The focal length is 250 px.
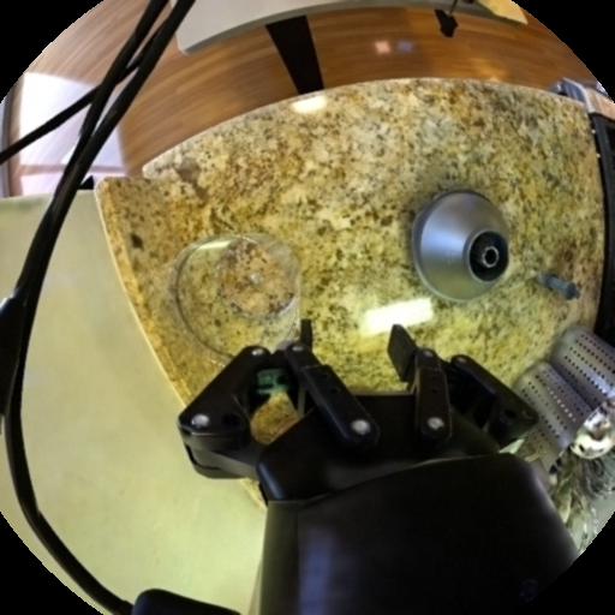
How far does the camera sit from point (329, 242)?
29.9cm

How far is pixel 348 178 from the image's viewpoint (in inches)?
10.56

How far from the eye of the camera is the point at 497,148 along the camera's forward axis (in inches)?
8.79

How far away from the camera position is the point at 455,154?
0.239 m

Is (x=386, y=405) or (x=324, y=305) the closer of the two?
(x=386, y=405)

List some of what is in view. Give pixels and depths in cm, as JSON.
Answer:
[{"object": "food processor blade", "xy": [550, 284], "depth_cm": 26.3}, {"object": "clear round container", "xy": [260, 303], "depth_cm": 33.3}, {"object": "grey lid", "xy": [464, 260], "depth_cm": 21.5}]

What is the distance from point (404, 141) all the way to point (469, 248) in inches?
5.98

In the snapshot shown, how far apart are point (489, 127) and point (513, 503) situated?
390mm

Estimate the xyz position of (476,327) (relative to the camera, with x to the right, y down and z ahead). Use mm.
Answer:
(251, 30, 321)

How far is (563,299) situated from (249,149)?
1.809 feet

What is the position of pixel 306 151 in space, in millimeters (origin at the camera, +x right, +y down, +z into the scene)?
(-1, -183, 260)

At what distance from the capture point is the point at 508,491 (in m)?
0.025

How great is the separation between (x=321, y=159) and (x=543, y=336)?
1.530 ft

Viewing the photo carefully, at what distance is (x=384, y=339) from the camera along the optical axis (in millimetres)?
341

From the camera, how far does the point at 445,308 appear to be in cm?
31.5

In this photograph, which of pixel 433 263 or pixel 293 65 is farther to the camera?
pixel 293 65

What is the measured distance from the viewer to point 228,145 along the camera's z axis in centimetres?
26.2

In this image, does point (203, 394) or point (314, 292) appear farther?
point (314, 292)
